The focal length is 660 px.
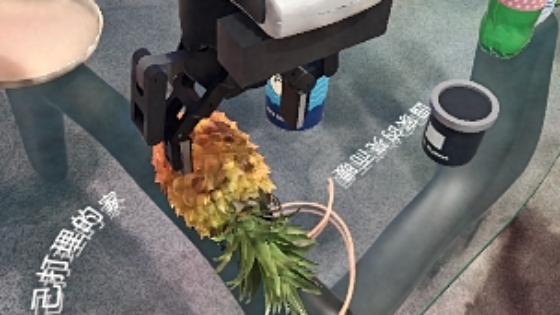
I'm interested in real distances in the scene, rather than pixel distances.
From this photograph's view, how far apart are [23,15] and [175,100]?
501mm

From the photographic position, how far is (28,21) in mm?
824

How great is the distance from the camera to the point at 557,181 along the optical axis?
121.6 centimetres

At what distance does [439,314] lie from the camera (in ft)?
3.349

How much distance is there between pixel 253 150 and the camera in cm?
60.5

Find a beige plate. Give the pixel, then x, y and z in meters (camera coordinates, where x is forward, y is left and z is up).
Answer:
(39, 35), at (0.806, 0.299, 0.151)

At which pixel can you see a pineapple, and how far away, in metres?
[266,244], 0.549 metres

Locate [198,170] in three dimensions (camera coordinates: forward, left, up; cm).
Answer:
(57.5, 7.2, -1.1)

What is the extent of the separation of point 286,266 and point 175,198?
0.444 feet

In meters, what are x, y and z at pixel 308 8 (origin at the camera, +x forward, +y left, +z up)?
(0.296, -0.013, 0.067)

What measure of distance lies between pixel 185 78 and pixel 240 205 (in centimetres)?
16.8

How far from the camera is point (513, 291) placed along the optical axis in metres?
1.055

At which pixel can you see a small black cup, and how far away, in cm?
[474, 109], 68.0 cm

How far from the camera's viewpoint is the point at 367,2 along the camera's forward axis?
1.039ft

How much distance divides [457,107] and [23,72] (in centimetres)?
49.2

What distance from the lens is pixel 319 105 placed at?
0.718 m

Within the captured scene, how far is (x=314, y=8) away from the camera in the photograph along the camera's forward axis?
0.298 meters
